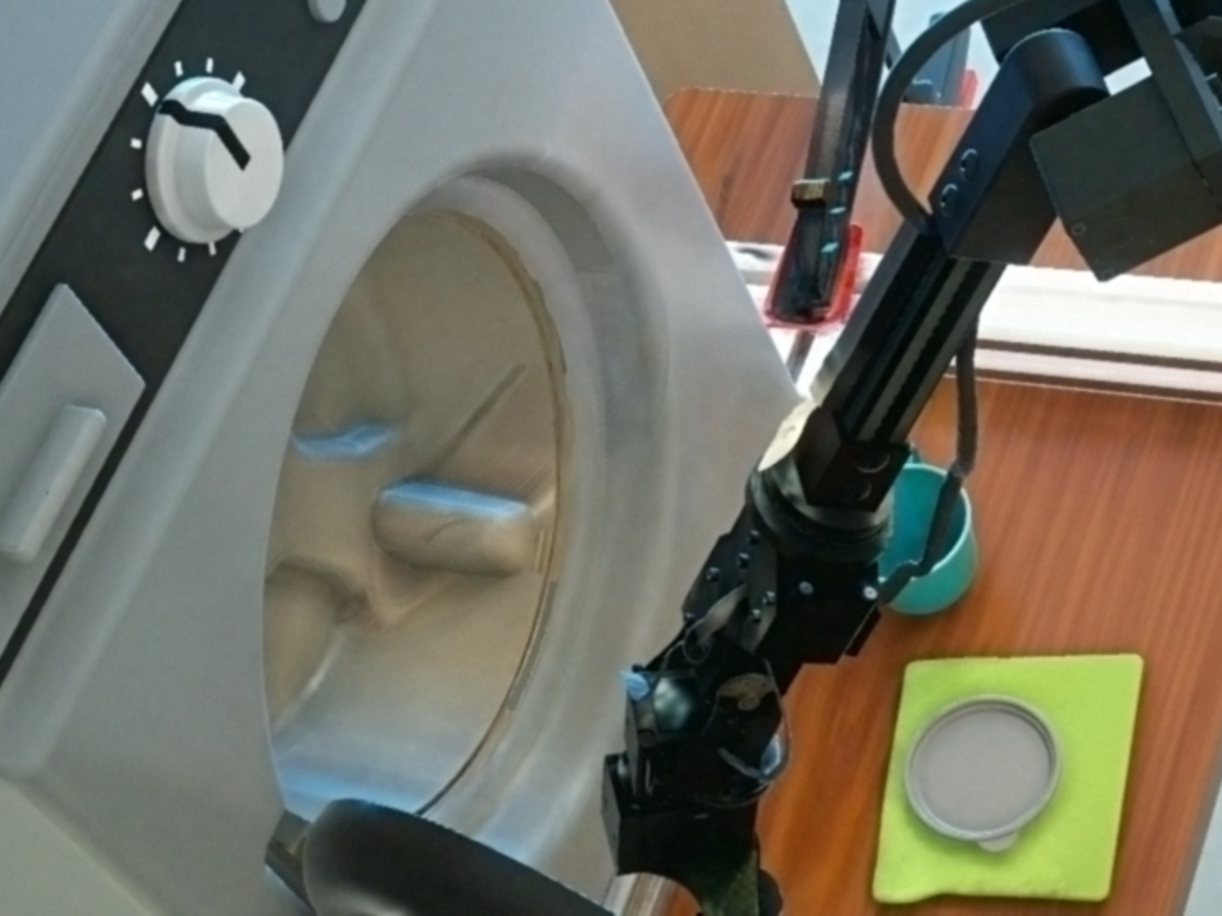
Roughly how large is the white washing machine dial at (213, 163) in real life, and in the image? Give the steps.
Real size ≈ 5.0 cm
Edges: (213, 78), (213, 242)
Size in the image = 242 − 78 = 164 px
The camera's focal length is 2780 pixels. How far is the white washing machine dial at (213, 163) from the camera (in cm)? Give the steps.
Distance = focal length × real size / size in the image = 2780 × 5.0 / 164 = 84.8 cm
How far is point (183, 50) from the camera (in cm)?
83.1
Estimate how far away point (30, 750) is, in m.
0.79
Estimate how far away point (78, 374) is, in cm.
79.7
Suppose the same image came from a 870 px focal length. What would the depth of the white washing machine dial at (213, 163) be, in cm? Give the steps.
Distance = focal length × real size / size in the image = 870 × 5.0 / 164 = 26.5 cm
